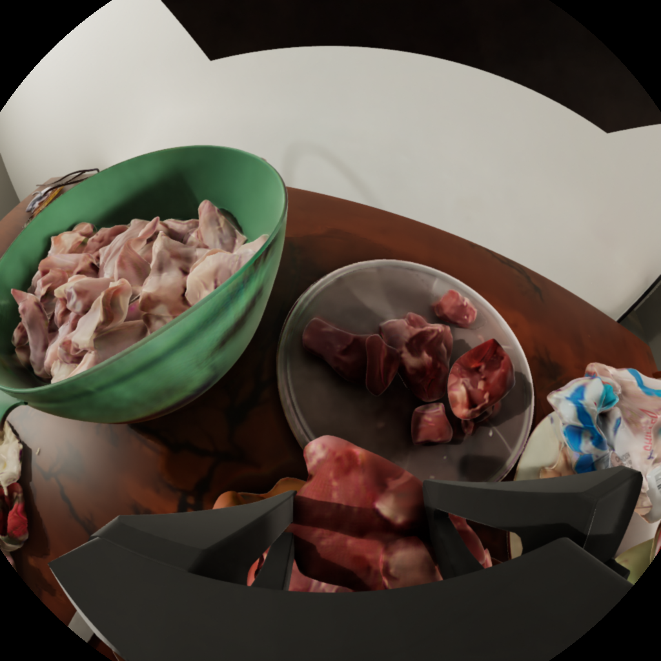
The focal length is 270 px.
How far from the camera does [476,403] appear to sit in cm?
18.2

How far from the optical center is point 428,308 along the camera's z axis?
0.294 m

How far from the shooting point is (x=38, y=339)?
120mm

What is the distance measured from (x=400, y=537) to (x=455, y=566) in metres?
0.023

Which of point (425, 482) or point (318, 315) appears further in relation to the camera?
point (318, 315)

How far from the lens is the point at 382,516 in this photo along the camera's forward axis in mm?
75

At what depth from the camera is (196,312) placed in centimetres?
10.5

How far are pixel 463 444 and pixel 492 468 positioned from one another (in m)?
0.040

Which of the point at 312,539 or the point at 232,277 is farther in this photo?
the point at 232,277

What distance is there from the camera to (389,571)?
0.201 feet

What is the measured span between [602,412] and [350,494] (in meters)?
0.310

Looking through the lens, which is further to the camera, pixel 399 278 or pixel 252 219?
pixel 399 278

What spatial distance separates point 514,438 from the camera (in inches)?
8.40

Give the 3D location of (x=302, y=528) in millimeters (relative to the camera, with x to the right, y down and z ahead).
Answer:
(-10, 67, 76)

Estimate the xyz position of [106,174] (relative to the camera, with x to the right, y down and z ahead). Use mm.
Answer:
(-250, -174, 195)

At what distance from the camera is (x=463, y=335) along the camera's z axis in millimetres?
278

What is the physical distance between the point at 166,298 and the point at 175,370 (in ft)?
0.226
